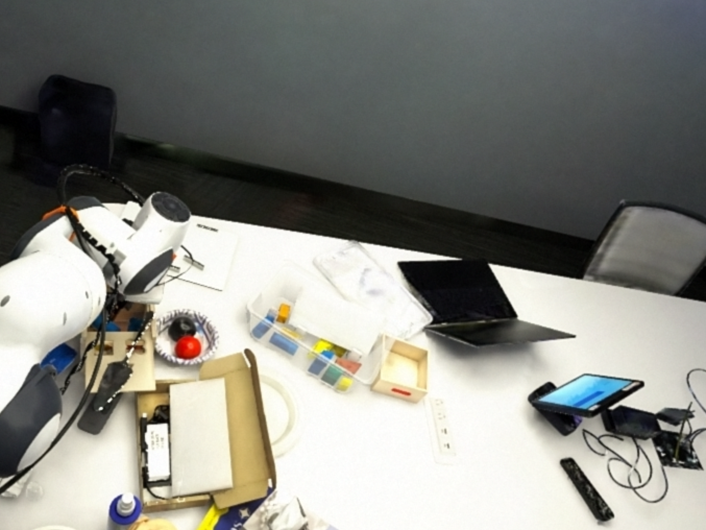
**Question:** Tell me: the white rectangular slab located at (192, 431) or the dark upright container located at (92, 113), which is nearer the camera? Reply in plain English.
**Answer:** That would be the white rectangular slab.

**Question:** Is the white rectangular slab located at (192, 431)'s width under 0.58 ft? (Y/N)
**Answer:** Y

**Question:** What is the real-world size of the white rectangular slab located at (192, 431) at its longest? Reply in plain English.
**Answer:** Maybe 0.8 ft.

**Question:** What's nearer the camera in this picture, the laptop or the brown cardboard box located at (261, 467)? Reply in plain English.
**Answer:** Looks like the brown cardboard box.

